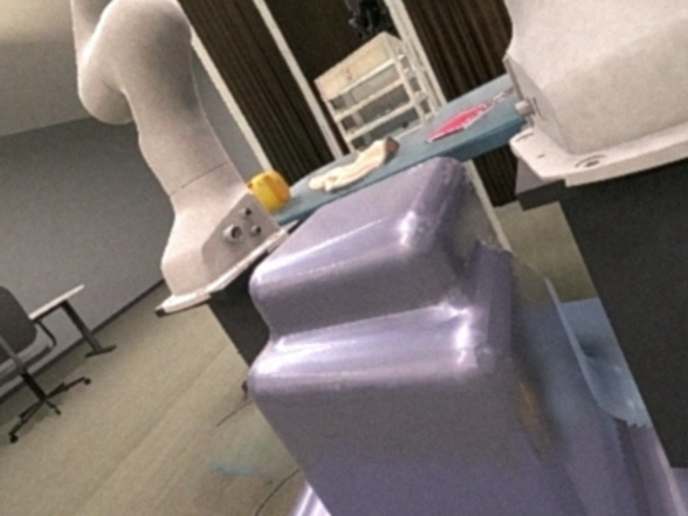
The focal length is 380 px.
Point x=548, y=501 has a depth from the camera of 11.5 inches.
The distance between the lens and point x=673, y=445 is 16.6 inches.
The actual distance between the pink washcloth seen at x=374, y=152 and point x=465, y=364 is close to 23.7 inches.
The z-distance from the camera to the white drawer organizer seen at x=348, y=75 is 36.9 inches.
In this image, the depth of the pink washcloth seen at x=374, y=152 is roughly 31.0 inches.
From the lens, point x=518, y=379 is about 10.6 inches away.
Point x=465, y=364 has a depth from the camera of 10.3 inches.
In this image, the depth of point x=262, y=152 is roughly 52.4 inches.
